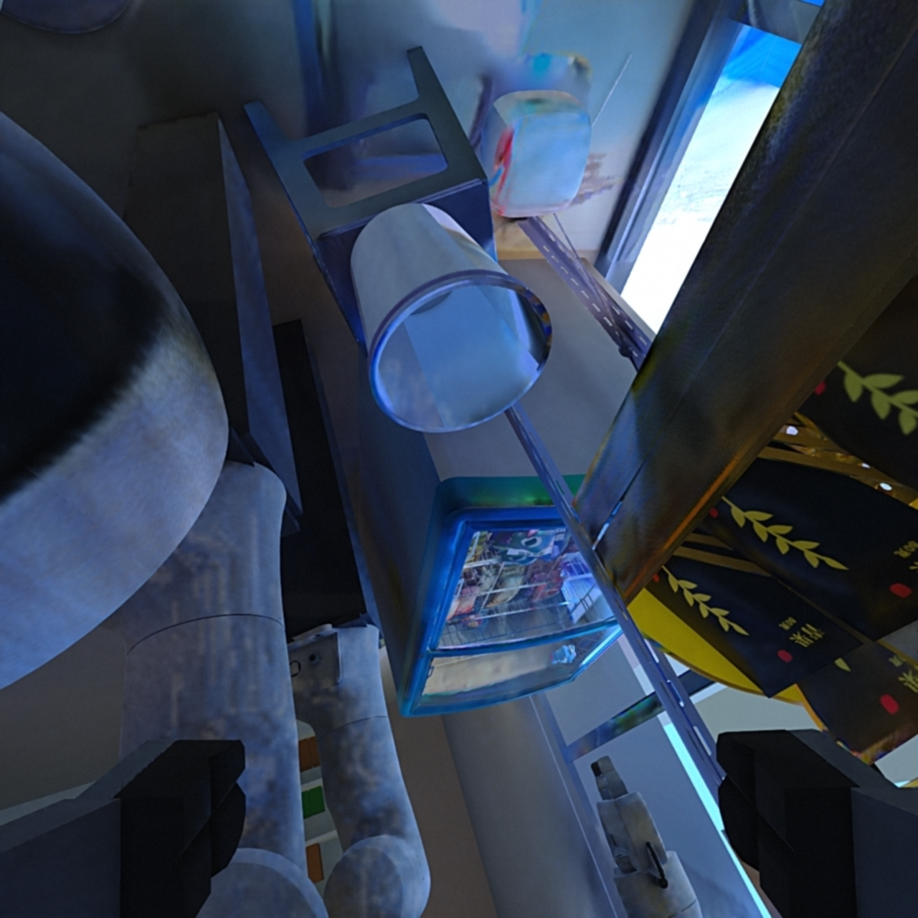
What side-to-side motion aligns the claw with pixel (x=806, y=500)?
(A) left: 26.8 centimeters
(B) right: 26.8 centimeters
B
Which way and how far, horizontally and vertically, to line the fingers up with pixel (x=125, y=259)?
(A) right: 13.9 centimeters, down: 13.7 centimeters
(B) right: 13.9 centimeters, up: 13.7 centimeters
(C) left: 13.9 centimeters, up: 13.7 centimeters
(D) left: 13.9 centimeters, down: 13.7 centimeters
C
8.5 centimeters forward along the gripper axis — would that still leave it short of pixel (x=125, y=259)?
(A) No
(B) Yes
B
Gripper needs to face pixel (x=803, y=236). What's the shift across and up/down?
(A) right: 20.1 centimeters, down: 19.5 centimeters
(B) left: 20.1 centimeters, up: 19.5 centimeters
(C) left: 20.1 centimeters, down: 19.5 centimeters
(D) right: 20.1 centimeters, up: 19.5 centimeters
D
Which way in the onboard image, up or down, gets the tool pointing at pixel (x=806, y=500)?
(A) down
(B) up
B
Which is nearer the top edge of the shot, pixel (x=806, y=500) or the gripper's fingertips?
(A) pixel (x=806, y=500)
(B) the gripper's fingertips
A
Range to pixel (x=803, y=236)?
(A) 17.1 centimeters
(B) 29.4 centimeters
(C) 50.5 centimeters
B
